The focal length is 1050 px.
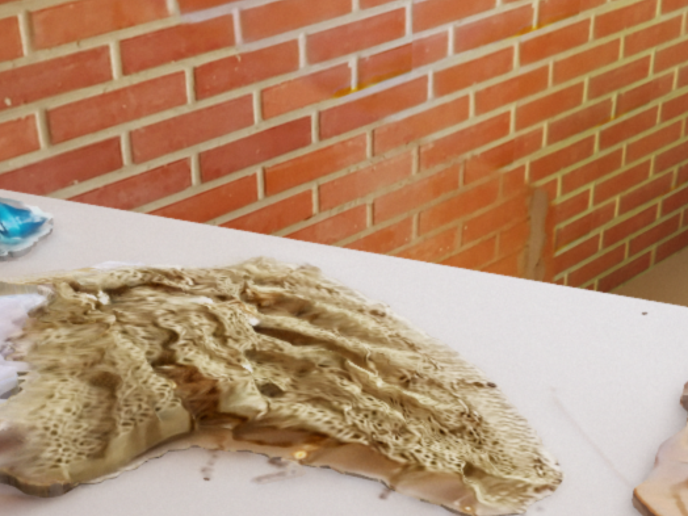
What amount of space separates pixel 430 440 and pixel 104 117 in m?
0.836

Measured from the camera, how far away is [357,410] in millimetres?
880

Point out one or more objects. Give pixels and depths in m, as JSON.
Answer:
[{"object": "gold lace", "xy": [363, 387], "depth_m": 0.905}]

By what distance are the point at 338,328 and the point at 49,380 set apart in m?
0.280

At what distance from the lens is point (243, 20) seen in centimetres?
160.8

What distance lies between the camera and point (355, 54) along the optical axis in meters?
1.799

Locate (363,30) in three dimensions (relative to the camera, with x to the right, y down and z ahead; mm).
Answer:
(31, -388, 1792)

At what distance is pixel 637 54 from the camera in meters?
2.408

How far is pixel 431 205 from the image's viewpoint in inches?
82.36

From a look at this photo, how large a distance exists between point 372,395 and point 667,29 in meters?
1.831

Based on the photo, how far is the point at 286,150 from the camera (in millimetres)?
1769

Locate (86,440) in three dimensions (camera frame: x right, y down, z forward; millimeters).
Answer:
(-211, 149, 843)

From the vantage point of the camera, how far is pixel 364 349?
96.4 centimetres

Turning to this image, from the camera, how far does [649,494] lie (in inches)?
31.64

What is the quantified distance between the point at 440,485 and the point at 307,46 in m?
1.052
